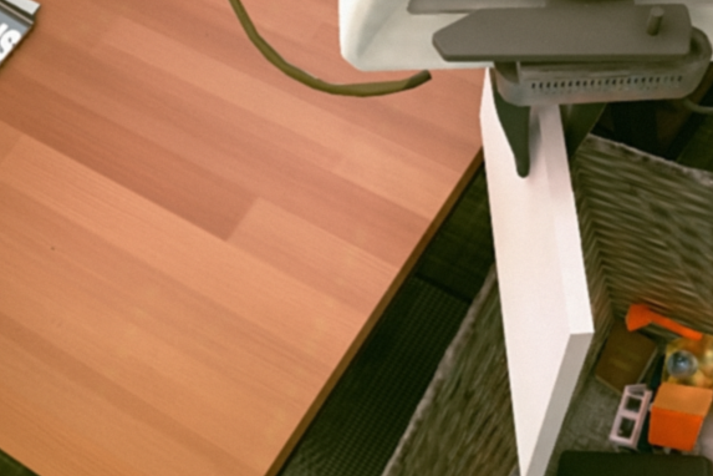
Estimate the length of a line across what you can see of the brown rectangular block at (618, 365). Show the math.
Actual size ≈ 6.9 cm
Edges: (607, 387), (638, 332)
Size in pixels = √((638 - 607)² + (387 - 332)²) = 63 px
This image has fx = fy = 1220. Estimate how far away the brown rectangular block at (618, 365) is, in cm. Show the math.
Distance = focal length × actual size / size in pixels = 1220 × 6.9 / 63 = 133.6 cm
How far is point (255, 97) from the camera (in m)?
0.99
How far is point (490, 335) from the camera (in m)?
1.03
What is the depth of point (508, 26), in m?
0.48
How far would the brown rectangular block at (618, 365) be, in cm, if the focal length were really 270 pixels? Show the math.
Distance = focal length × actual size / size in pixels = 270 × 6.9 / 63 = 29.6 cm
